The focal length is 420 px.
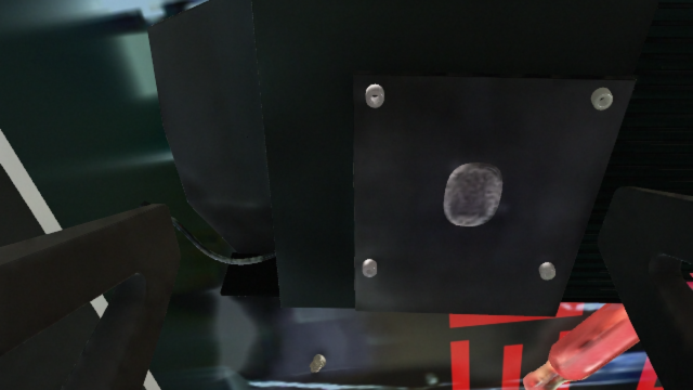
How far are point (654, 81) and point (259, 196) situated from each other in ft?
0.348

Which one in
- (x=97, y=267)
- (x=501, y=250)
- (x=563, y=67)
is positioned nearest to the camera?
(x=97, y=267)

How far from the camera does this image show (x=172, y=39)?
10.8 centimetres

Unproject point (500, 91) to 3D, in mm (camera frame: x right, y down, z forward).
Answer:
(30, -20, 82)

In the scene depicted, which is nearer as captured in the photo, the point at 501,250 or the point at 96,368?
the point at 96,368

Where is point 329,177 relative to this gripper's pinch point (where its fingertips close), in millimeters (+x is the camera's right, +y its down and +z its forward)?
(-13, -10, 8)

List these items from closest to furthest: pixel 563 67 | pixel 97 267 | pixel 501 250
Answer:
pixel 97 267, pixel 563 67, pixel 501 250

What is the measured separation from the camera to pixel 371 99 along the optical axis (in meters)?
0.082

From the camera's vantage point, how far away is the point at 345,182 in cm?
9.5

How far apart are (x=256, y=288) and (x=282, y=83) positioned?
72mm

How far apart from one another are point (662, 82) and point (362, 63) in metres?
0.066

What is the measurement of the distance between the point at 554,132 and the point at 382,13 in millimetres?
43

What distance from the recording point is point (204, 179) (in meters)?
0.129

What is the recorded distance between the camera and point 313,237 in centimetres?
10.3

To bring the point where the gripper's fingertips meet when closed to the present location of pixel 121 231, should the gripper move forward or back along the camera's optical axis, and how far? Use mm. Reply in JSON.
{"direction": "back", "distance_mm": 20}

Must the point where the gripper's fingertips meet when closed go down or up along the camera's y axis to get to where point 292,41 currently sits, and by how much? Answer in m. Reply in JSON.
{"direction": "up", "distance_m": 0.035}

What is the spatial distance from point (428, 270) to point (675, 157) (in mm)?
66

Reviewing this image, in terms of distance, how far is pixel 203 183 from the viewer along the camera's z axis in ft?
0.426

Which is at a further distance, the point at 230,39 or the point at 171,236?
the point at 230,39

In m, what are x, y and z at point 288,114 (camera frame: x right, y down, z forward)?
(-0.012, -0.017, 0.087)

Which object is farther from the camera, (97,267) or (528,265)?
(528,265)

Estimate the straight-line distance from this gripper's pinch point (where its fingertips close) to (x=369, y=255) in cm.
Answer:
2.0

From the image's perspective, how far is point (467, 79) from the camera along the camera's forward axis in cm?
8.1

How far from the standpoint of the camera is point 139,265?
71mm

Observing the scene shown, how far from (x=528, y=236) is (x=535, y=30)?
47 millimetres

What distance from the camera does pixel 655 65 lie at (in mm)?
90

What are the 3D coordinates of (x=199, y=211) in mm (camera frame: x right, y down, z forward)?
(-48, 5, 135)
